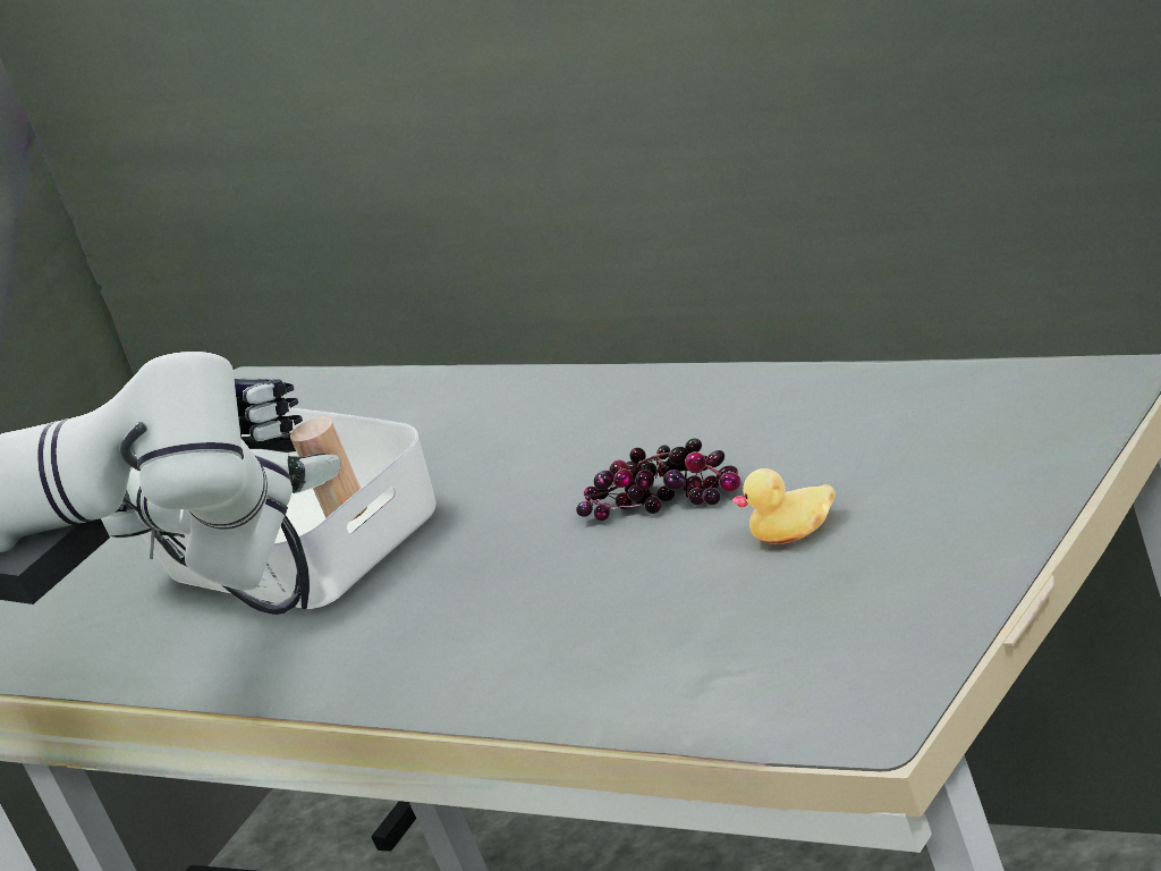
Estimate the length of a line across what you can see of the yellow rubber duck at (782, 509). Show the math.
True size ≈ 8.6 cm
Opposite edges: (734, 497), (824, 521)
Apparent size = √((824 - 734)² + (521 - 497)²) = 93 px
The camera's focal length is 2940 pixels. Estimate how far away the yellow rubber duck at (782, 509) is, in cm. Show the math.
Depth = focal length · true size / apparent size = 2940 · 8.6 / 93 = 271.9 cm
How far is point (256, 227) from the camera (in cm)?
355.3
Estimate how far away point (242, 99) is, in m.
3.442
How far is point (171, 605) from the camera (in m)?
3.043
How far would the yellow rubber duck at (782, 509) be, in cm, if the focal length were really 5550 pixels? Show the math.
Depth = focal length · true size / apparent size = 5550 · 8.6 / 93 = 513.2 cm
